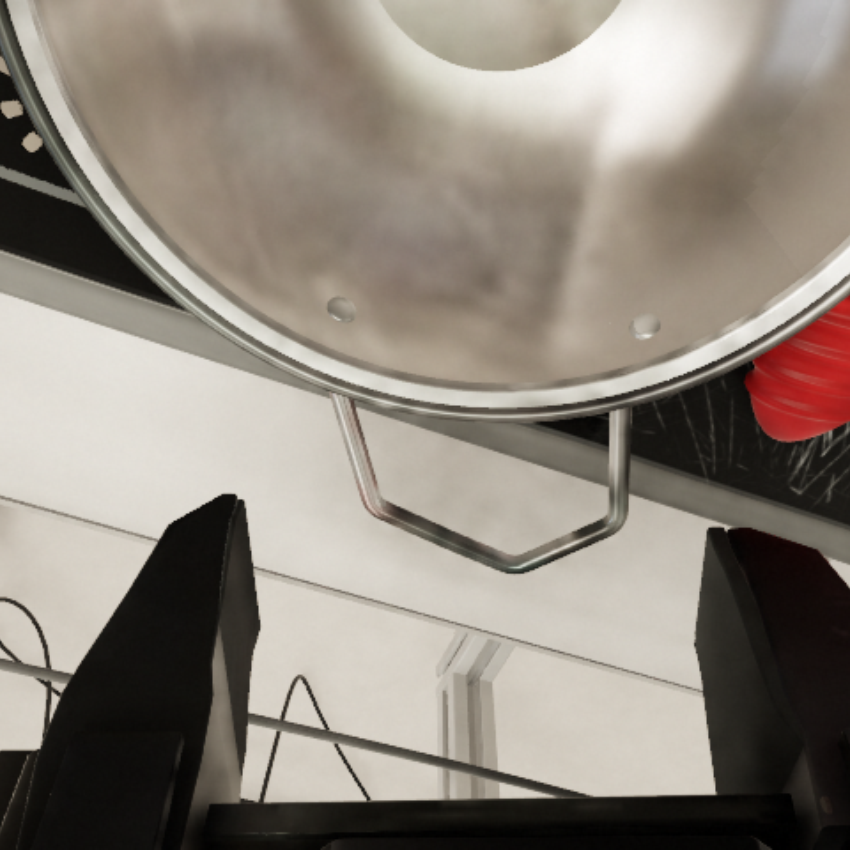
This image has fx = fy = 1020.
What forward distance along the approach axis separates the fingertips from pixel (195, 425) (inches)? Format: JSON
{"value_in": 1.5}
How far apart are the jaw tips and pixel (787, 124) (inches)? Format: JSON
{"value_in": 2.5}
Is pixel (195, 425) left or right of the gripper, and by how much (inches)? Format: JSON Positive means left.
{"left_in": 1.7}
